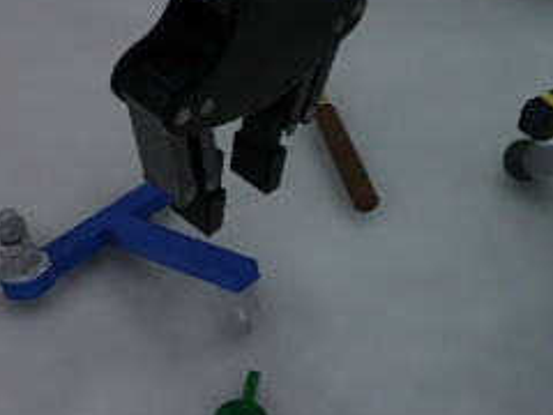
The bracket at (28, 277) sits 47 cm from the camera.
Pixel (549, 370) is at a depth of 47 cm.
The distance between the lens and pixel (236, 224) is 52 cm.
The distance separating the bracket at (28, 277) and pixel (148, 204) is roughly 6 cm.
